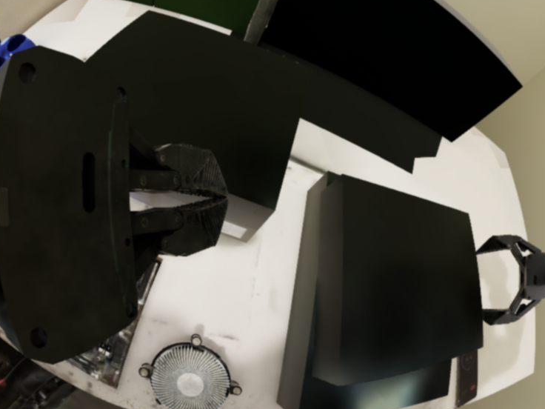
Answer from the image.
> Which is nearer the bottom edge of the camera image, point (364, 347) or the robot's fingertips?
point (364, 347)
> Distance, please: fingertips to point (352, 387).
approx. 0.271 m
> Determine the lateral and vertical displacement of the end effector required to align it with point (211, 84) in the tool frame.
0.053 m left, then 0.132 m up
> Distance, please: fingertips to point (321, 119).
approx. 0.367 m
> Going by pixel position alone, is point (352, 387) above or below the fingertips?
below
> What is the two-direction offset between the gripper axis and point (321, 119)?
0.062 m right, then 0.150 m up
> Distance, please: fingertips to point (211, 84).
approx. 0.160 m
